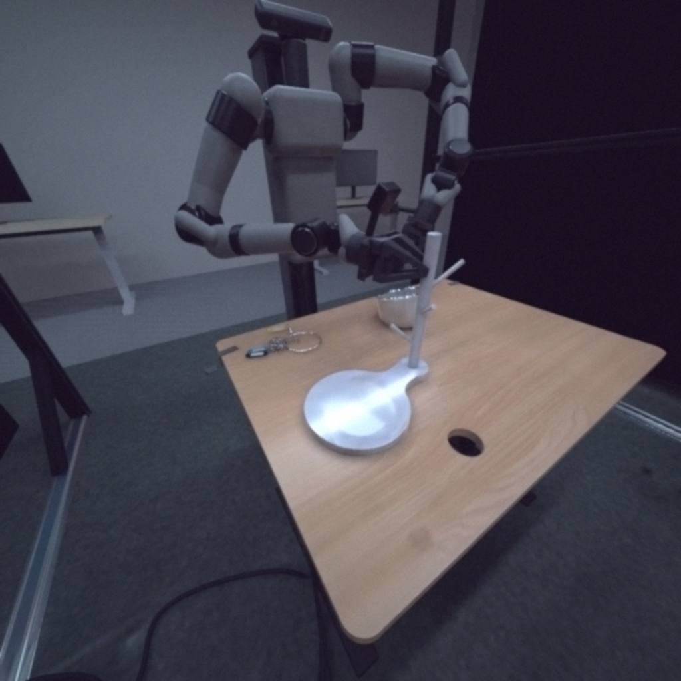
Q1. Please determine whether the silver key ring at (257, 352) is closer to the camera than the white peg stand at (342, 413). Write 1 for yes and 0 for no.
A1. 0

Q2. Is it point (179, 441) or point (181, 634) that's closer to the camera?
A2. point (181, 634)

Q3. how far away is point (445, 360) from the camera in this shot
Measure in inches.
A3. 22.5

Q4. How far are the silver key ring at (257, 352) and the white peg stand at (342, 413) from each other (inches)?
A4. 10.9

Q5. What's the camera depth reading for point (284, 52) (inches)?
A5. 25.4

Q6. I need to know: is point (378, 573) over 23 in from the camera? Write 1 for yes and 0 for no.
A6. 0

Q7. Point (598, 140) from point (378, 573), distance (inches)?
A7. 60.8

